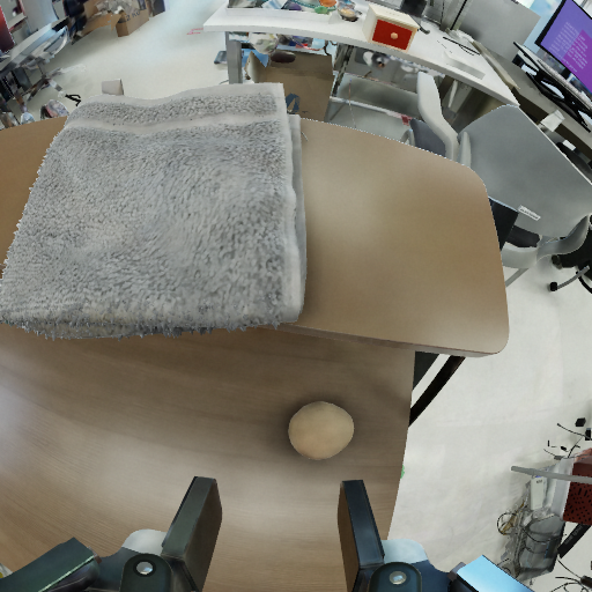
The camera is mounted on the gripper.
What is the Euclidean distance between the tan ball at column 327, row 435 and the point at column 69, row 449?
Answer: I get 254 millimeters.
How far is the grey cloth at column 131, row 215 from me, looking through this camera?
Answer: The depth is 123 millimeters.
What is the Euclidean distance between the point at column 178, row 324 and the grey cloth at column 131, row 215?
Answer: Looks like 64 millimeters.
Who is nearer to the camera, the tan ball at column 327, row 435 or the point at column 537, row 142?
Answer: The closer one is the tan ball at column 327, row 435.
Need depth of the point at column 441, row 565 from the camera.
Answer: Depth: 731 millimeters.
